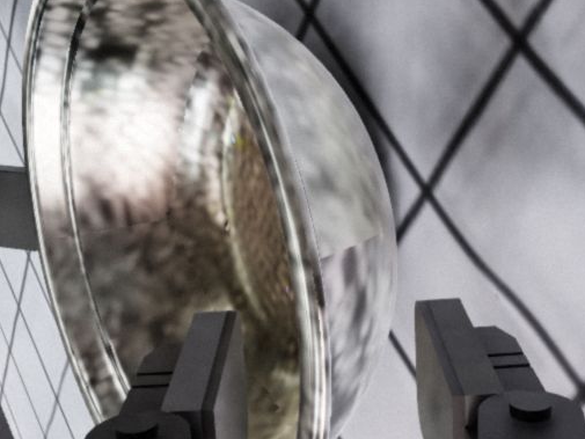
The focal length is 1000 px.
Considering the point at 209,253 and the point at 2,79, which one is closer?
the point at 209,253

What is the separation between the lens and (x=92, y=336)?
257 millimetres

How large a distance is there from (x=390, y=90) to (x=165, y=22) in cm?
6.2

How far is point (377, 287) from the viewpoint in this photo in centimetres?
17.9

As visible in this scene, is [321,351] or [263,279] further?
[263,279]

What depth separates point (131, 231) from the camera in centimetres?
26.0

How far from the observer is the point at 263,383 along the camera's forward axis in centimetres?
24.1

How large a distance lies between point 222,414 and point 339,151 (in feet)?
0.19

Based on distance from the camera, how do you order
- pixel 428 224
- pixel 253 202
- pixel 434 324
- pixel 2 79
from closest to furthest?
pixel 434 324 < pixel 428 224 < pixel 253 202 < pixel 2 79

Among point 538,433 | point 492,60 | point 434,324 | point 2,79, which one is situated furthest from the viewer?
point 2,79

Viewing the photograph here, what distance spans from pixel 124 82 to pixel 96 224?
0.04m

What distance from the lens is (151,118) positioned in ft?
0.82

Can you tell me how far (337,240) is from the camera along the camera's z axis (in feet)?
0.55

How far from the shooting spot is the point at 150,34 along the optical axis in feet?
0.76

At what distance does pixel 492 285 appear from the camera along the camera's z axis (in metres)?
0.18

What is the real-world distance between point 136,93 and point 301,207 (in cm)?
10.8

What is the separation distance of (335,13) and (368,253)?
0.179 ft

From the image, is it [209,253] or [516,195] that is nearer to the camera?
[516,195]

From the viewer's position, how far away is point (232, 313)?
153 millimetres

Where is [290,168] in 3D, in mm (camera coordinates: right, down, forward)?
(0, -8, 150)

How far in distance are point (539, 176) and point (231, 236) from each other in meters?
0.11

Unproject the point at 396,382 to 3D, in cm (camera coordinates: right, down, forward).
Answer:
(2.2, 3.4, 21.0)

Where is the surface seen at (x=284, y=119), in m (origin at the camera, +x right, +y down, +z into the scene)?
(-0.001, -0.017, 0.166)
